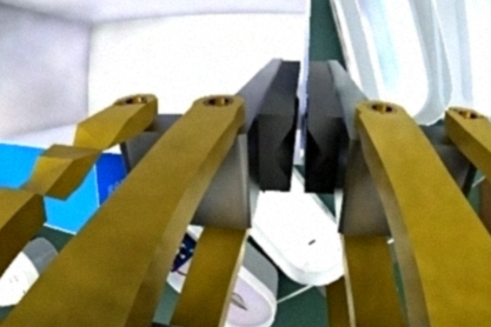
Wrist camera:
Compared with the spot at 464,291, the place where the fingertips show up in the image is higher.
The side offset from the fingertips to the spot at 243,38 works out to 0.046m to the left.
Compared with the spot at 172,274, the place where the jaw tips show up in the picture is higher.
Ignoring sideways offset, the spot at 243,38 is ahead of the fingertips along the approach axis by 0.098m.
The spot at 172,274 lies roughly 0.284m from the fingertips.
